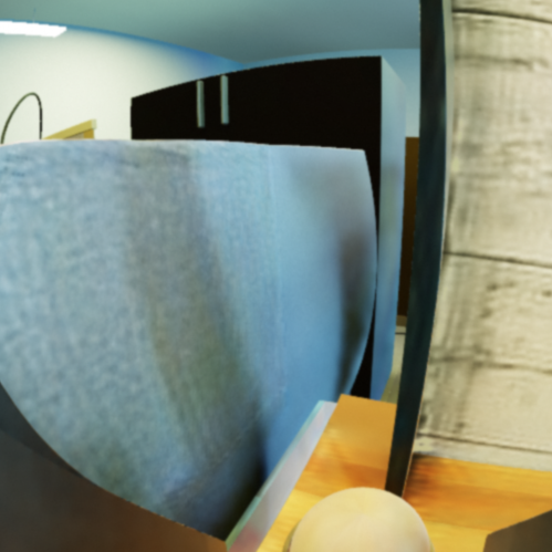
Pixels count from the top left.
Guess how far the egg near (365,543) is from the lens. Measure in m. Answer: Depth: 0.074 m.
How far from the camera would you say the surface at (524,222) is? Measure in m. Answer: Somewhere near 0.138 m.
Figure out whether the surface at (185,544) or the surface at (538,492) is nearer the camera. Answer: The surface at (185,544).
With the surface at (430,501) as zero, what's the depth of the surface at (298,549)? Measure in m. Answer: -0.076 m.
